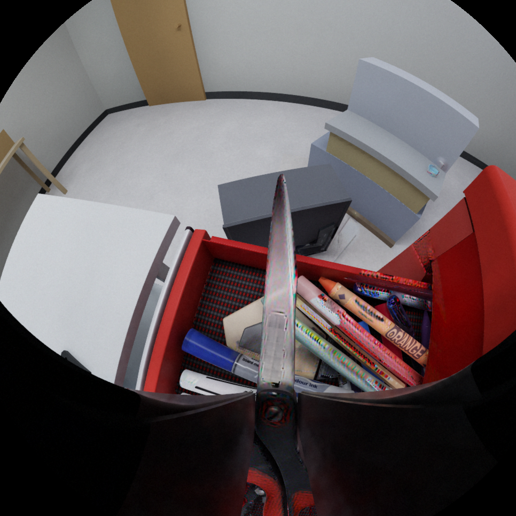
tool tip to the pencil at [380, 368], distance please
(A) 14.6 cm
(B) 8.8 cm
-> (B)
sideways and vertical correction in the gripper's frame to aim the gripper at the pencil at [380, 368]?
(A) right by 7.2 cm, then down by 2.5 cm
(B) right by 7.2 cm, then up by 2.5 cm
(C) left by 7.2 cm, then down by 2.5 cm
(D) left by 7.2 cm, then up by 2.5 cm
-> (A)
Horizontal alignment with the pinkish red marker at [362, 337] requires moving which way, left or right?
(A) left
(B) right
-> (B)
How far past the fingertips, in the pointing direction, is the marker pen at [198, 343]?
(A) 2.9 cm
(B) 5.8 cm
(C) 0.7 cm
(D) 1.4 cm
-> (B)
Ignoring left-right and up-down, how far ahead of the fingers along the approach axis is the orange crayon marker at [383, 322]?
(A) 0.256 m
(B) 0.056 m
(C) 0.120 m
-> (B)
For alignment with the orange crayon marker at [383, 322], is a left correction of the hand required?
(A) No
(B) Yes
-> (A)
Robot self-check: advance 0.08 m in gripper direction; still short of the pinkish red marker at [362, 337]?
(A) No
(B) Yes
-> (A)
